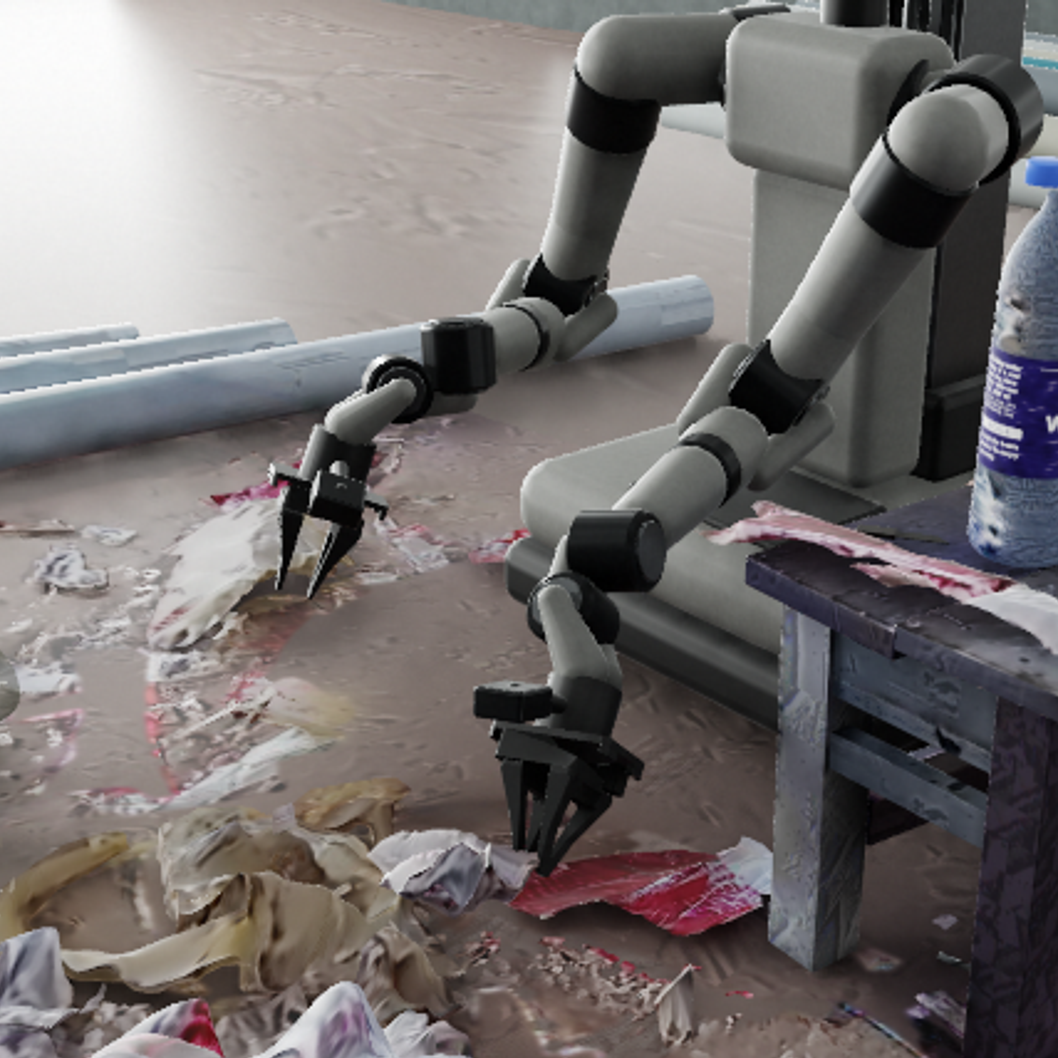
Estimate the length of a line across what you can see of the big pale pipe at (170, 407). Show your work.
True span ≈ 8.9 cm
Edges: (164, 366), (176, 438)
Apparent span = √((176 - 164)² + (438 - 366)²) = 73 px
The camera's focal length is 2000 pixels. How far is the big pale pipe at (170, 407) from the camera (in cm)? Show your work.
Distance = focal length · true span / apparent span = 2000 · 8.9 / 73 = 243.8 cm
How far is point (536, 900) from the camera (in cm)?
157.2
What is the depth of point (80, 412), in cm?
237.8
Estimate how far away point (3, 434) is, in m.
2.322
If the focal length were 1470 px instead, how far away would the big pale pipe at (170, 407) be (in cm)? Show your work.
Distance = focal length · true span / apparent span = 1470 · 8.9 / 73 = 179.2 cm
